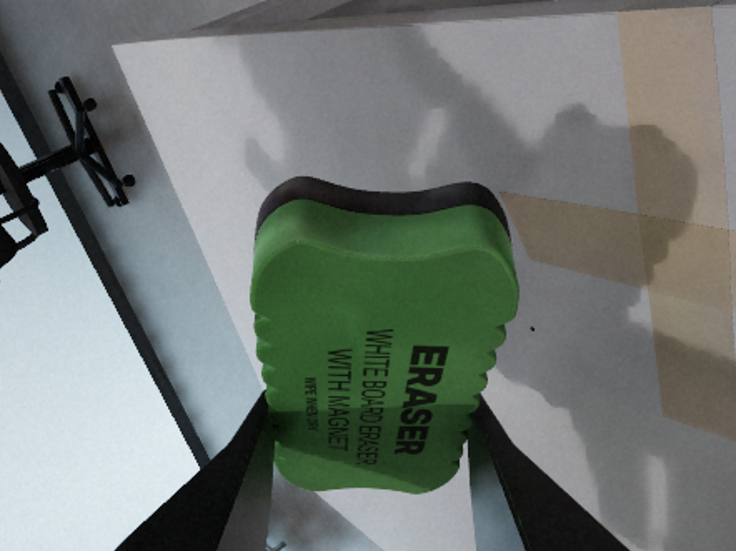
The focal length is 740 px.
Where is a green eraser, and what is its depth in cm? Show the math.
Location: (372, 323)
Edges: (254, 332), (504, 339)
Size in the image = √((504 - 254)² + (339 - 332)²) = 250 px
True size ≈ 5.4 cm
Distance from the camera = focal length · true size / size in the image = 740 · 5.4 / 250 = 16.0 cm
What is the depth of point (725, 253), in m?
0.189
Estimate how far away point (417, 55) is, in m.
0.244
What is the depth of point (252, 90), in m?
0.351
